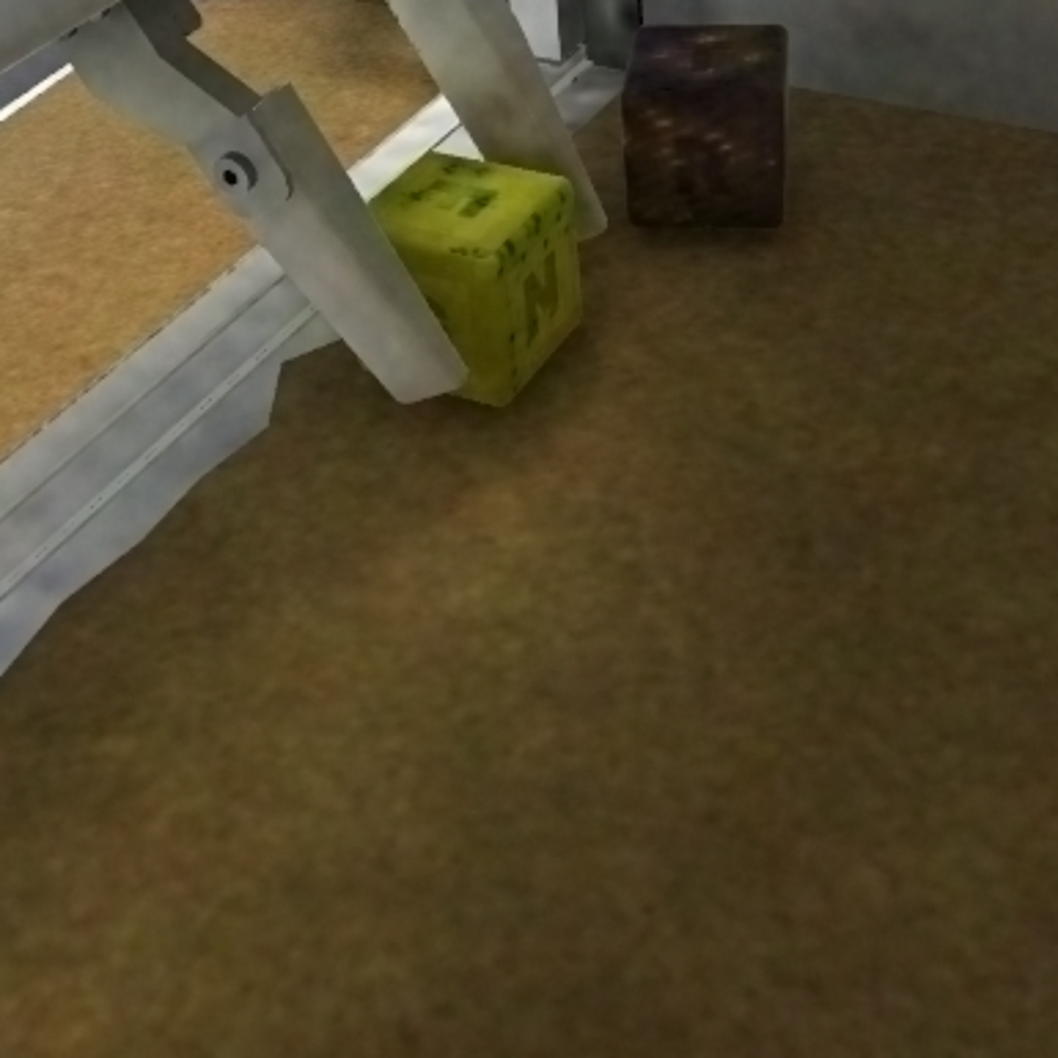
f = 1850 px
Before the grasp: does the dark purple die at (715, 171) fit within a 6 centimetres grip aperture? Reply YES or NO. YES
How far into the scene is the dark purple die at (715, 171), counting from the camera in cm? ~41.7 centimetres
